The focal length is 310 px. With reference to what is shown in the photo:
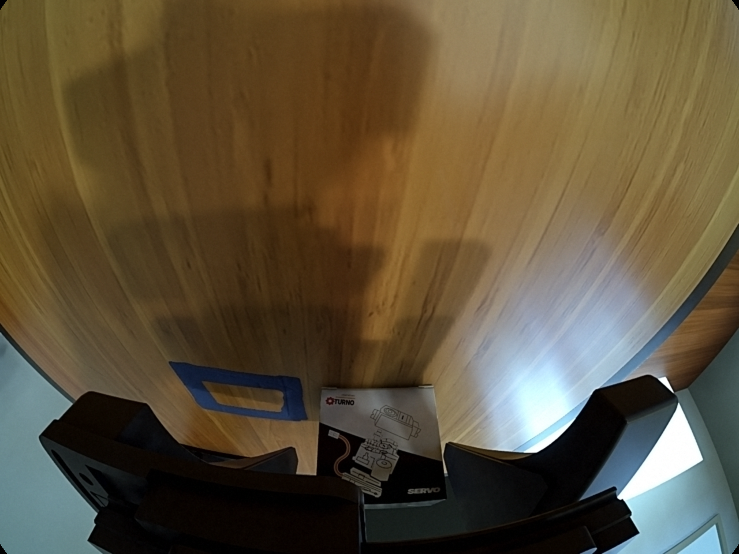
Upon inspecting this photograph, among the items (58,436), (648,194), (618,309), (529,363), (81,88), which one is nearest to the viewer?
(58,436)

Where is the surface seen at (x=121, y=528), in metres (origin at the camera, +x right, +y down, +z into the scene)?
(-0.036, 0.036, 0.024)

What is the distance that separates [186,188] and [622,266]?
0.162 meters

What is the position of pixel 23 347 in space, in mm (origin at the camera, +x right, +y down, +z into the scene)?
(-316, 64, 155)

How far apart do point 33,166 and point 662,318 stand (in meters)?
0.316

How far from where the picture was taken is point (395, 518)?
2.988 feet

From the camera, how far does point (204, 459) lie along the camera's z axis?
10.58 inches

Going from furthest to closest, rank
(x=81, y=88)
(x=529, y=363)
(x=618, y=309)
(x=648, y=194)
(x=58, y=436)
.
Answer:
(x=529, y=363) → (x=618, y=309) → (x=648, y=194) → (x=81, y=88) → (x=58, y=436)

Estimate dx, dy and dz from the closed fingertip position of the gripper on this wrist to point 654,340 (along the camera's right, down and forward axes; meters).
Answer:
(0.195, -0.045, 0.010)

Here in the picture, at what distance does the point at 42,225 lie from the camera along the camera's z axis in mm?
79

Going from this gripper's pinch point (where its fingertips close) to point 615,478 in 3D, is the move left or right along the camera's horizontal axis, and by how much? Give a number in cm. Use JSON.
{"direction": "right", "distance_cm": 5.3}

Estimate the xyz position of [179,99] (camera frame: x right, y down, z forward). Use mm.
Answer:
(-47, -44, 60)

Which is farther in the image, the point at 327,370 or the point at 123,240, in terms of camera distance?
the point at 327,370

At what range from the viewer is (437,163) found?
7.6cm

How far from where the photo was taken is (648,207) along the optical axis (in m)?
0.081

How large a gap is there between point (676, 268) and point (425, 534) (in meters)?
1.199

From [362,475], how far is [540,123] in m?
0.148

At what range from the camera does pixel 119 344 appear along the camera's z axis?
13.5 cm

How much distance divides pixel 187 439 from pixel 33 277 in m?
0.231

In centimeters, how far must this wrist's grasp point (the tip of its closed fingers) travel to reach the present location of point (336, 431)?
2.2

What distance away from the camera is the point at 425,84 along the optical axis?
0.062 m

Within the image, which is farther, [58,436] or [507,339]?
[507,339]

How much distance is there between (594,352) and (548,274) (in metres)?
0.093

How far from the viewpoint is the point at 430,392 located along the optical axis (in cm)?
15.3

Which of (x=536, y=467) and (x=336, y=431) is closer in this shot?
(x=536, y=467)

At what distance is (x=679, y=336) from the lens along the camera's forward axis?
40.46 inches

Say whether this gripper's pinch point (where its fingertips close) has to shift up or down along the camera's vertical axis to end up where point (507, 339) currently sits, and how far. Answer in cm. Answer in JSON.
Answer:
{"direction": "up", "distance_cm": 6.0}
